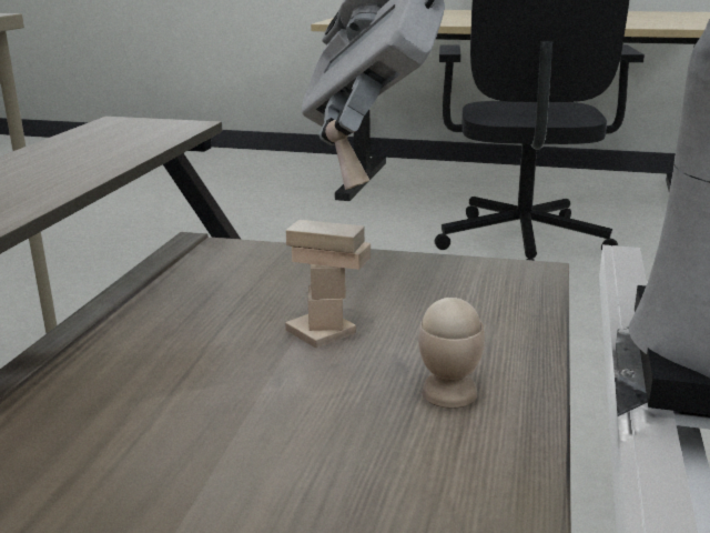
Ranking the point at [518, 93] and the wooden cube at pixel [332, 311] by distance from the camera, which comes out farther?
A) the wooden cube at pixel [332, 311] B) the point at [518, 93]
B)
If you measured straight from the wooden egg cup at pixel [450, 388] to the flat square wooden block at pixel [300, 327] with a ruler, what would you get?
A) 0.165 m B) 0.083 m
A)
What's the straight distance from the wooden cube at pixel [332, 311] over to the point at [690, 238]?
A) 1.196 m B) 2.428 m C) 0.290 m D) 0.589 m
C)
